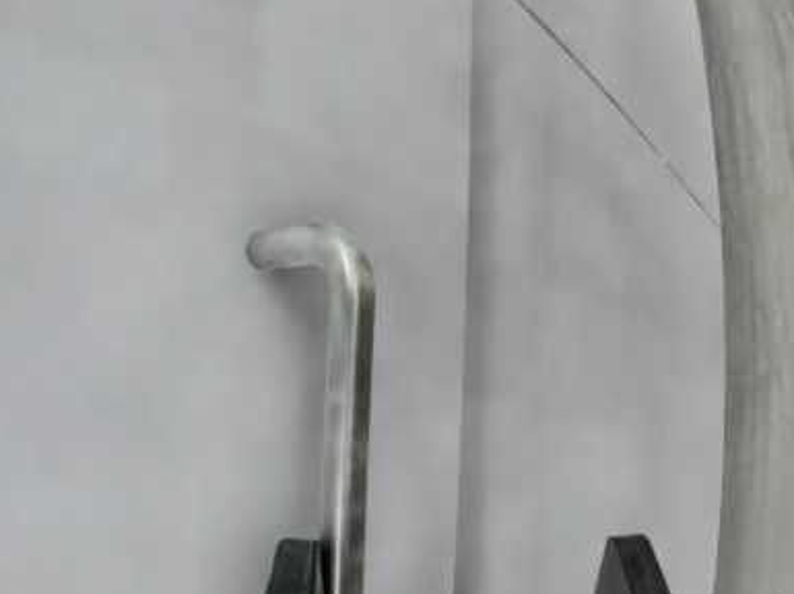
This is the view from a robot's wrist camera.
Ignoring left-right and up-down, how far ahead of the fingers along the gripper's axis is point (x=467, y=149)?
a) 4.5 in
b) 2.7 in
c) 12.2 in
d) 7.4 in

a) 4.5 in

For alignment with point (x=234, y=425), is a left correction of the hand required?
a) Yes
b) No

a) Yes

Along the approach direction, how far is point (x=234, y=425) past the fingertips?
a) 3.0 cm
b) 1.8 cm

b) 1.8 cm

